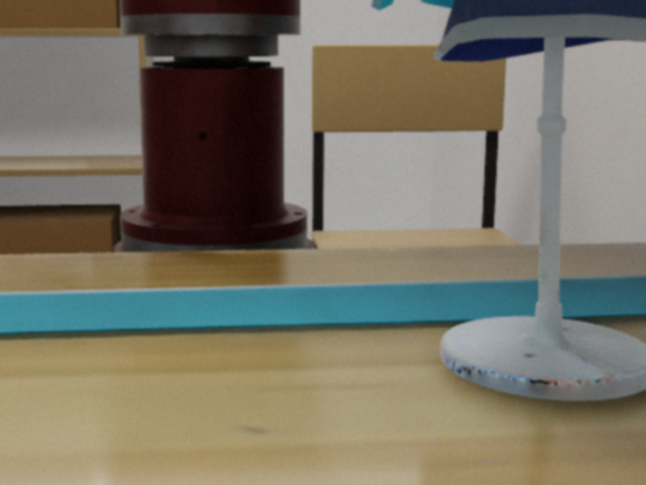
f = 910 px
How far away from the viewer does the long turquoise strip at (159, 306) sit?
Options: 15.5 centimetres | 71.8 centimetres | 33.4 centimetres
33.4 centimetres

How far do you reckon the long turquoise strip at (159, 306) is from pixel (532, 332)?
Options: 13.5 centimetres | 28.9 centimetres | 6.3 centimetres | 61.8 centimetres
13.5 centimetres

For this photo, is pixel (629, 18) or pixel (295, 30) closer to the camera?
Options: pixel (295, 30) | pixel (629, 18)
pixel (629, 18)

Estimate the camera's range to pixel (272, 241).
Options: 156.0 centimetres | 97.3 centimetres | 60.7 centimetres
60.7 centimetres

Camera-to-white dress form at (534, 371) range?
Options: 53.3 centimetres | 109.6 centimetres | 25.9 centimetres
25.9 centimetres

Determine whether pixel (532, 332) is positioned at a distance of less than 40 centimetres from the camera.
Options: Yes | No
Yes

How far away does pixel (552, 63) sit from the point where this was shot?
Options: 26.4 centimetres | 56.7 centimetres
26.4 centimetres

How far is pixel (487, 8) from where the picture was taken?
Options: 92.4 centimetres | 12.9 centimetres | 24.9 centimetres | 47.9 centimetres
24.9 centimetres

